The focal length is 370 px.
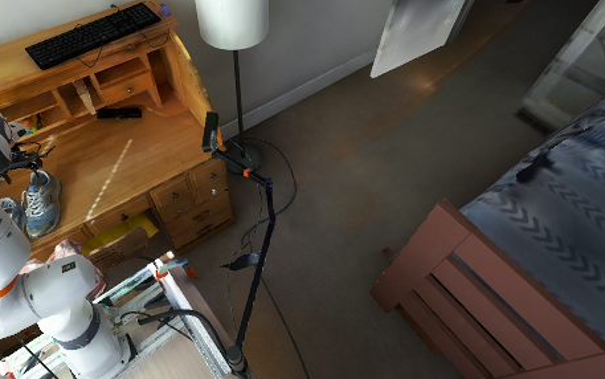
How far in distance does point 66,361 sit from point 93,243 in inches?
24.01

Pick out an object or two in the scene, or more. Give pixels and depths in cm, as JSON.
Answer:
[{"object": "small drawer", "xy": [127, 88], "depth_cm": 138.4}, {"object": "long wooden desk panel", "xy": [46, 81], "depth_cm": 113.4}, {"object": "wooden furniture", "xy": [186, 221], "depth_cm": 176.5}]

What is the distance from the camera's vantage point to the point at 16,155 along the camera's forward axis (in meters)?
1.027

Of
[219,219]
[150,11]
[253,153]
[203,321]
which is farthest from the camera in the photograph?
[253,153]

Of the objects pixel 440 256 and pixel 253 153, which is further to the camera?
pixel 253 153

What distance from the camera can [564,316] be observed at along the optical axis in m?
1.079

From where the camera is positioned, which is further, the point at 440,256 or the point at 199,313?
the point at 440,256

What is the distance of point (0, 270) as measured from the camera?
652 mm

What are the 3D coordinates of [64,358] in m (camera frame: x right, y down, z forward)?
(-0.673, 0.472, 1.000)

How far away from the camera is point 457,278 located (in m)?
1.360

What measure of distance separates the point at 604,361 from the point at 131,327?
1.239 metres

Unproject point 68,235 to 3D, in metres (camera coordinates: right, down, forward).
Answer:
(-0.882, 0.170, 1.299)

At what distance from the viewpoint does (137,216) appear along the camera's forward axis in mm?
1583

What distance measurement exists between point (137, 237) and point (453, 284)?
1150mm

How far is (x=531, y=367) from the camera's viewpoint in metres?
1.297

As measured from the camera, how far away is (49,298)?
0.744 meters

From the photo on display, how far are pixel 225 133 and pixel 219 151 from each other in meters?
1.190

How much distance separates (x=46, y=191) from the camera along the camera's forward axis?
123.6cm
